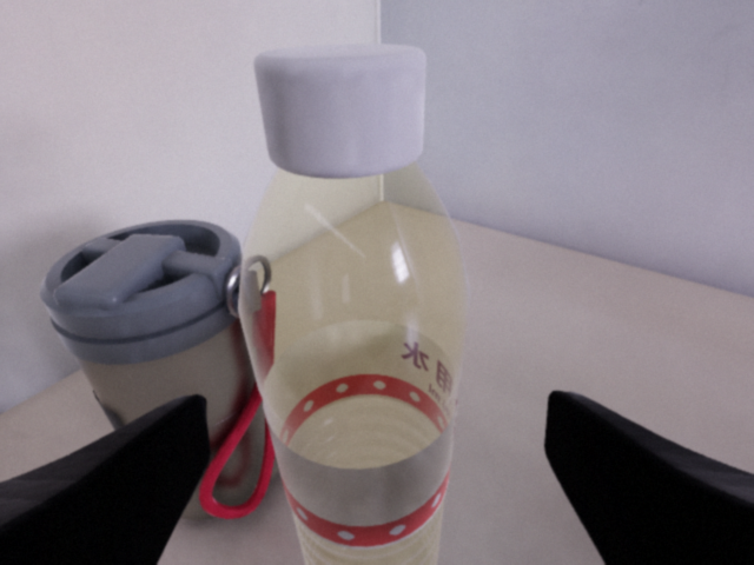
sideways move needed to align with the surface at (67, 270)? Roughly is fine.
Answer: Left by 13 cm.
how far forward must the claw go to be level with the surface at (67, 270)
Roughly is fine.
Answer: 6 cm.
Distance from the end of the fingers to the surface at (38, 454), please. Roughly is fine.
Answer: 26 cm.
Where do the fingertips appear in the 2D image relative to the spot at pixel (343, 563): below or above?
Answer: Above.
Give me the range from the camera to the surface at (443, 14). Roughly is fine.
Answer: 43 cm.
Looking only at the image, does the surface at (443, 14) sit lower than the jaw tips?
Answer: No.
